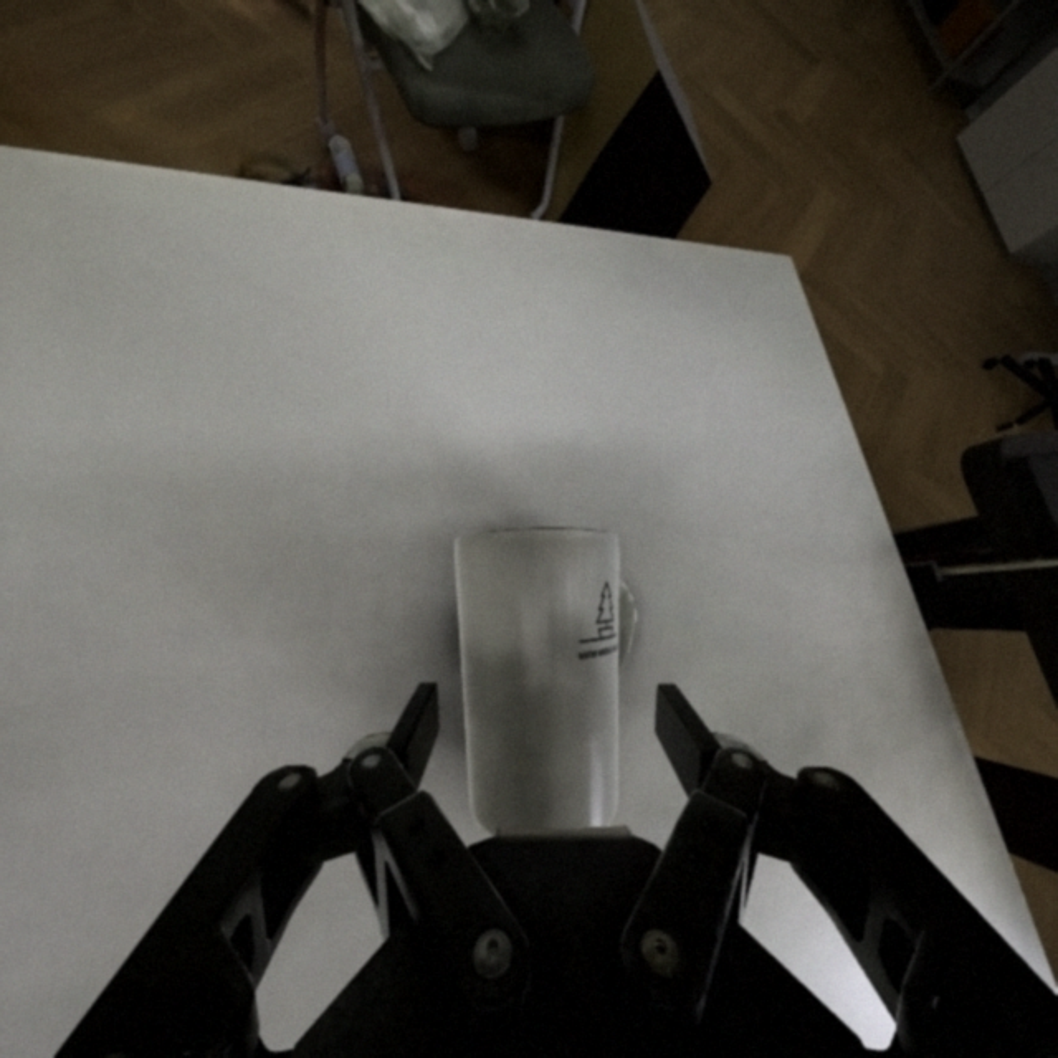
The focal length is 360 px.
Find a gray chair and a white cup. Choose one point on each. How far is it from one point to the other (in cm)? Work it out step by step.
Gray chair: pixel (475, 63), depth ~ 73.3 cm
White cup: pixel (566, 624), depth ~ 14.9 cm
Offset across the image ~ 98.2 cm
Depth offset = 73.3 - 14.9 = 58.4 cm
Distance = sqrt(offset across the image**2 + depth offset**2) = sqrt(98.2**2 + 58.4**2) = 114.3 cm
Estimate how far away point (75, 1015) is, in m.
0.144
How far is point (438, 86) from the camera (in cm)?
69.9
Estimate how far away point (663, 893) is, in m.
0.063
